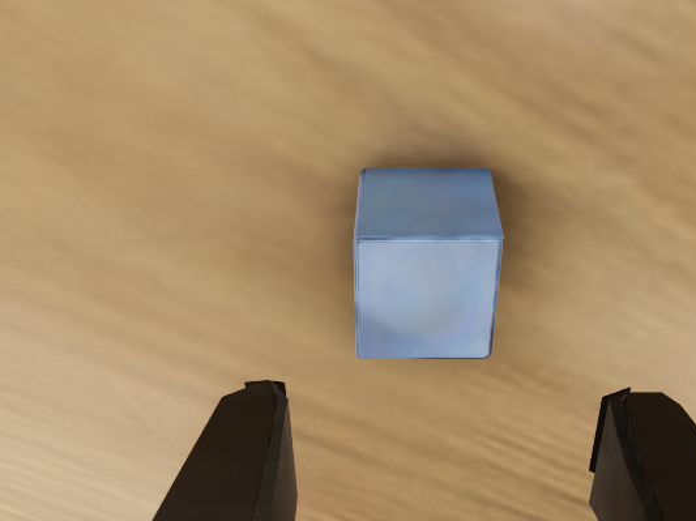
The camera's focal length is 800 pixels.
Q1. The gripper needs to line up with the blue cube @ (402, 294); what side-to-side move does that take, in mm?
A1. left by 7 millimeters

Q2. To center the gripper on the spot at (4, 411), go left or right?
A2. left

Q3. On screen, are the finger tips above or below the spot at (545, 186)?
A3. below

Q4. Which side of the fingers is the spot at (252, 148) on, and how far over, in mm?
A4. left by 39 millimeters

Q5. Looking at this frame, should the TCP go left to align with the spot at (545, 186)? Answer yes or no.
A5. no

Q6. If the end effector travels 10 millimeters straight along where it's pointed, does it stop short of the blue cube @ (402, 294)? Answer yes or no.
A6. yes

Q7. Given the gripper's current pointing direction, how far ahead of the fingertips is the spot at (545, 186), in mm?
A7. 58 millimeters

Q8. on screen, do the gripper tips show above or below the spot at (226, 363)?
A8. below

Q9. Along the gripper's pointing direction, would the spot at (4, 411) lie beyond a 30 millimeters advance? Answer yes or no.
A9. yes

